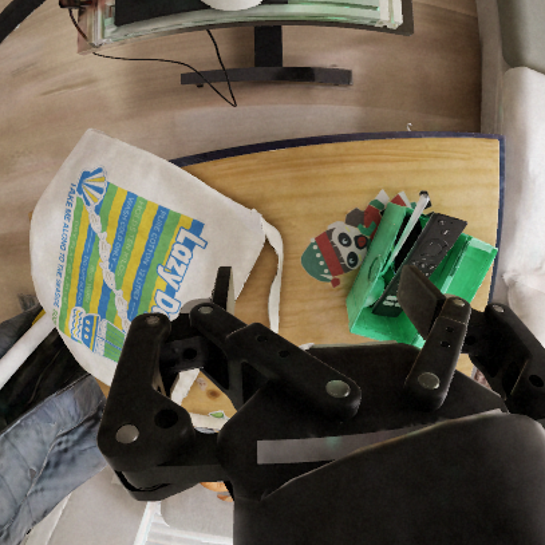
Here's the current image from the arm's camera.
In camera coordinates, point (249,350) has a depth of 9 centimetres.
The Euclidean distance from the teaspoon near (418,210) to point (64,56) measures 159 centimetres.
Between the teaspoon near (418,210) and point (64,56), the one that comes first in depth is the teaspoon near (418,210).
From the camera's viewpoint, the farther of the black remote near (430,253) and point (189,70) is point (189,70).
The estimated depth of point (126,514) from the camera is 113 centimetres.
